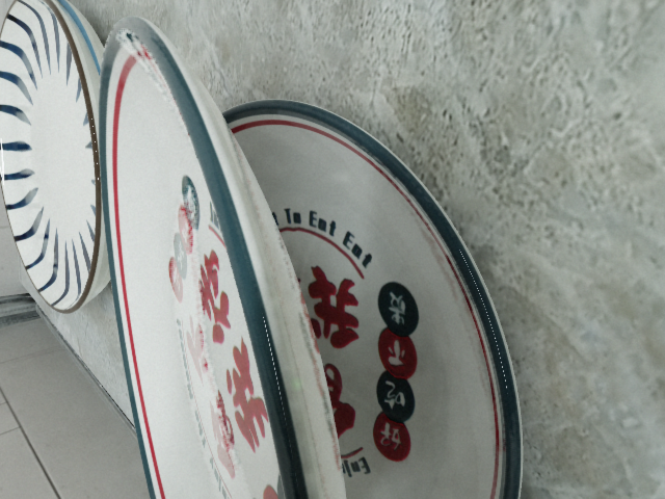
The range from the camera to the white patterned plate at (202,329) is 17 cm.
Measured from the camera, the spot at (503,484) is 12 cm away.
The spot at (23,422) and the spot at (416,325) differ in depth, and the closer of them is the spot at (416,325).
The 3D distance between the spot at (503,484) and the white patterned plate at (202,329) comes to 10 cm.
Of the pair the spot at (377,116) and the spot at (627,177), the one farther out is the spot at (377,116).
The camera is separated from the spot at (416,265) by 15 cm.
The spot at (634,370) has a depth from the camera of 12 cm.
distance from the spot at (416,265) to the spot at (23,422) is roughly 43 cm
